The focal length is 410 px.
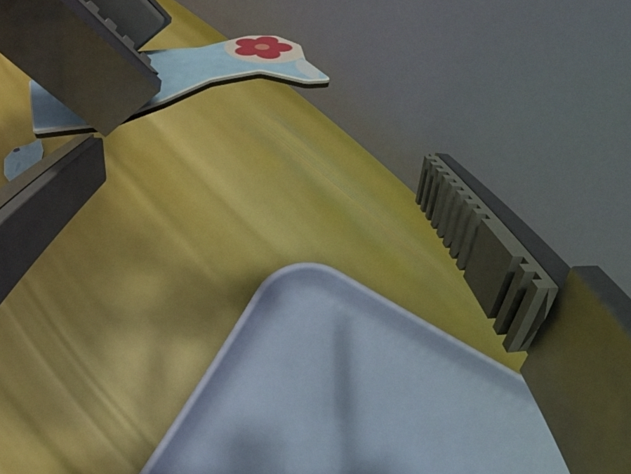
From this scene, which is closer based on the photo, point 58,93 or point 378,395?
point 58,93

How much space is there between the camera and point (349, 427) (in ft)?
0.645

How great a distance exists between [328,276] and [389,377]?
0.211ft

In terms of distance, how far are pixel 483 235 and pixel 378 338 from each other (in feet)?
0.534

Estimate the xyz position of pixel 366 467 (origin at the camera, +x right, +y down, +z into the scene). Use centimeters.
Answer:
(2.9, 11.8, 19.0)

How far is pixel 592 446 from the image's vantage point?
0.039 metres

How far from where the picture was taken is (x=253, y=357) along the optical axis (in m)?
0.198

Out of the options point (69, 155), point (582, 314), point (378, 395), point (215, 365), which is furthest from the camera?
point (378, 395)

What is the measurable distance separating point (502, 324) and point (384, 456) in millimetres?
169

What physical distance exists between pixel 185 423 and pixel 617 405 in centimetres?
17.5

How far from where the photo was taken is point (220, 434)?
179mm

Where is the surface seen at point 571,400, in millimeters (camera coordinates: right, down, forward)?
(34, 22, 45)

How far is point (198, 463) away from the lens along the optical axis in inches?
6.71

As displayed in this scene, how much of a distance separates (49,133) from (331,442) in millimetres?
188

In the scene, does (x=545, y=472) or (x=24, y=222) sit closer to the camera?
(x=24, y=222)

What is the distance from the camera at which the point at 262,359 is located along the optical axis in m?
0.199

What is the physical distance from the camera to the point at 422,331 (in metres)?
0.221

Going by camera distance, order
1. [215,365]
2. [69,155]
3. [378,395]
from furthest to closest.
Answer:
[378,395]
[215,365]
[69,155]

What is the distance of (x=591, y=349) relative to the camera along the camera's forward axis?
0.142ft

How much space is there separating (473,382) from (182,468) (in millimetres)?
165

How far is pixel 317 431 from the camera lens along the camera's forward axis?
7.55 inches

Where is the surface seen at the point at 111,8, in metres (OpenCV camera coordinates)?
(-0.039, -0.045, 0.065)

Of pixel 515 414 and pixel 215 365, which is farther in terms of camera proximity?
pixel 515 414
